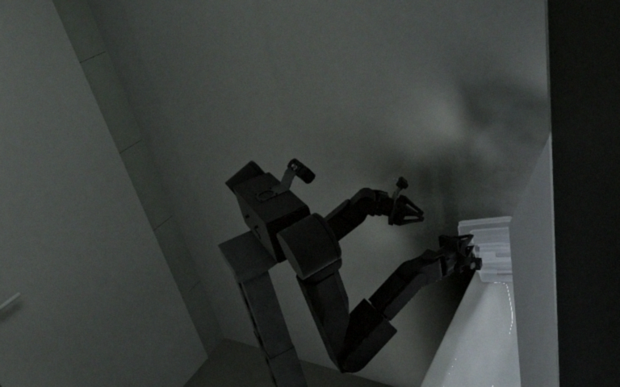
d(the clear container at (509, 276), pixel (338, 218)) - 0.54 meters.
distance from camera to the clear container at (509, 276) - 1.65 meters.
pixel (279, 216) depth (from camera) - 1.30 meters.
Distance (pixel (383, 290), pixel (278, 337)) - 0.31 meters.
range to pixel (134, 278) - 2.46 meters.
